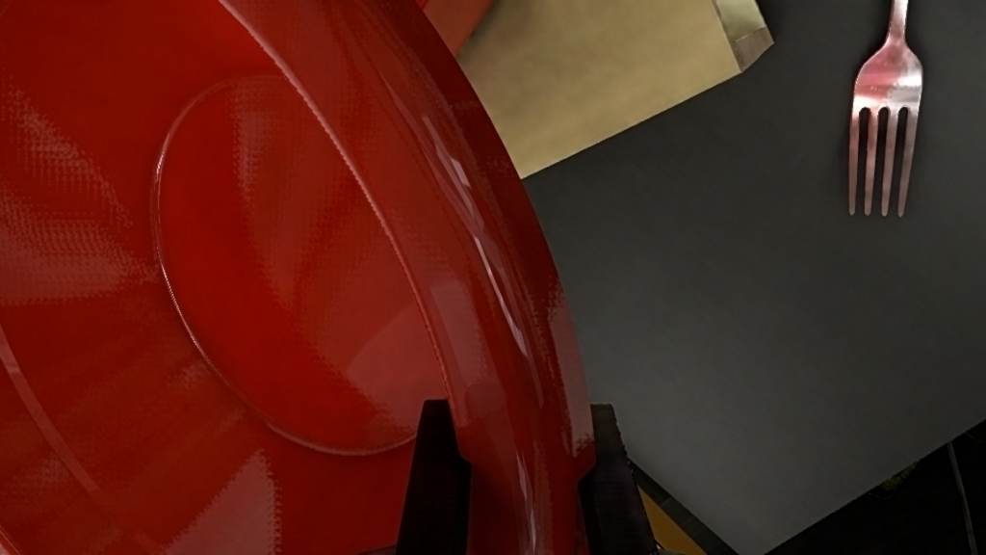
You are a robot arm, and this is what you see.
- sideways and up-down fingertip shift to the silver fork at pixel 897,75: Right by 16 cm, up by 3 cm
- gripper approach offset of the silver fork at pixel 897,75: 20 cm
